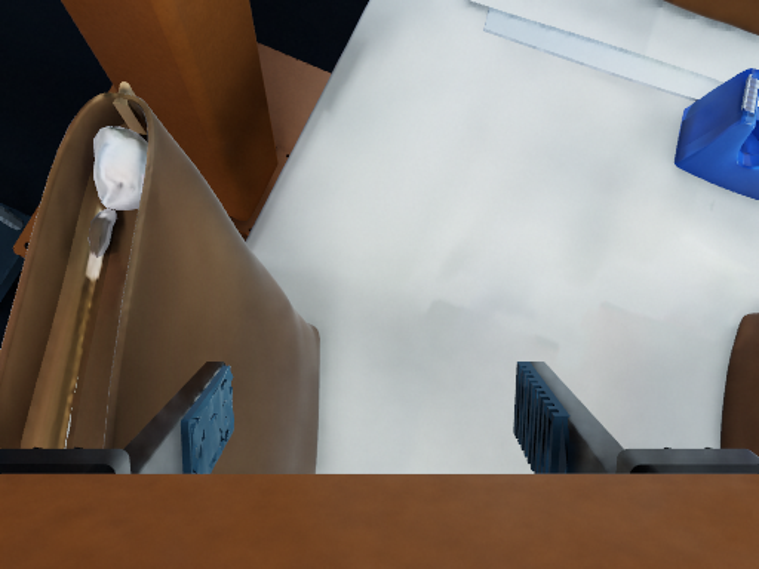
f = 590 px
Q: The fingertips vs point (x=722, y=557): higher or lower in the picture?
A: In the picture, the fingertips appear higher than point (x=722, y=557).
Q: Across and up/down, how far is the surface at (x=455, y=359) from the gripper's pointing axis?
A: To center the surface at (x=455, y=359) on the tool axis, the gripper moves 7.0 cm right and 10.1 cm down.
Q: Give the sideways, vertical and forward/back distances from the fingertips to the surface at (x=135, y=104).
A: I'd say 10.1 cm left, 9.6 cm up and 8.3 cm forward.
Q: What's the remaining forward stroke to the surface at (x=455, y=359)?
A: 33.0 cm ahead.
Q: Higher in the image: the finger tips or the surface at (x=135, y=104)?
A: The surface at (x=135, y=104) is higher in the image.
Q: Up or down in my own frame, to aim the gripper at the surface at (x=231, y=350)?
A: To aim directly at the surface at (x=231, y=350), the end effector must shift, in its own frame, down.
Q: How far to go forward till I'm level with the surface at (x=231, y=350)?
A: That'd be 10.7 cm.
